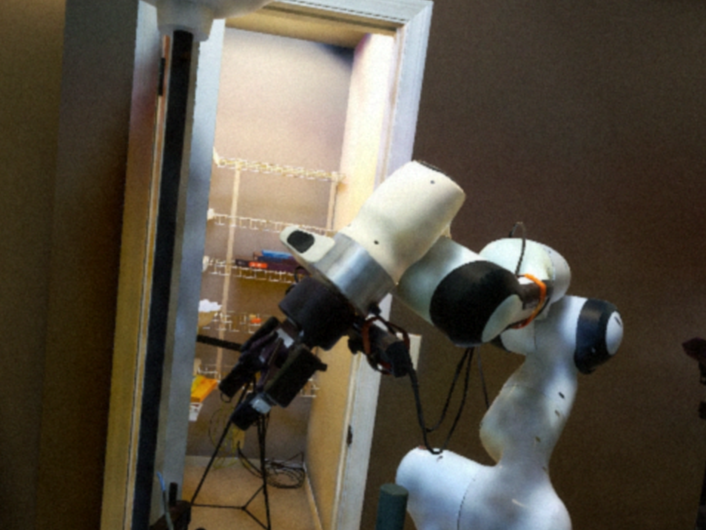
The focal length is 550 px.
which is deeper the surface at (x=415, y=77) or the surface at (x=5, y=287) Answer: surface at (x=415, y=77)
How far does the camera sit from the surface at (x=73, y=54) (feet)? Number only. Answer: 4.3
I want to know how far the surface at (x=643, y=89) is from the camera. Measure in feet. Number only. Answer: 5.4
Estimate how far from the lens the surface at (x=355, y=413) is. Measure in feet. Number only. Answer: 5.1
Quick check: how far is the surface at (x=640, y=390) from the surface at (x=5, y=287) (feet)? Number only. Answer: 5.8
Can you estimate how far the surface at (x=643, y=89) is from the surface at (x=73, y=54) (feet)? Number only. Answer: 5.0
